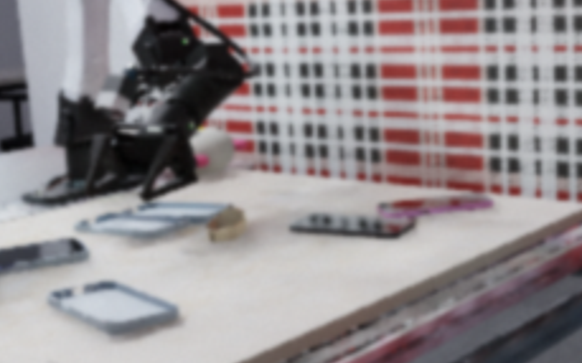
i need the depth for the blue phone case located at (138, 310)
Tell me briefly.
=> 0.99 m or so.
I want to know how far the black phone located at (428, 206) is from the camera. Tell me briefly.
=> It's 1.31 m away.
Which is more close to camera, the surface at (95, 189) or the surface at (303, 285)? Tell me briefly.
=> It's the surface at (303, 285).
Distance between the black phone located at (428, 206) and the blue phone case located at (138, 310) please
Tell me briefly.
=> It comes to 0.46 m.
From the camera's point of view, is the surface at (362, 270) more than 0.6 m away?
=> yes
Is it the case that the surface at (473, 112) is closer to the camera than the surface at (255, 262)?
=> no
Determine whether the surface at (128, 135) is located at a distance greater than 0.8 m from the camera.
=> yes
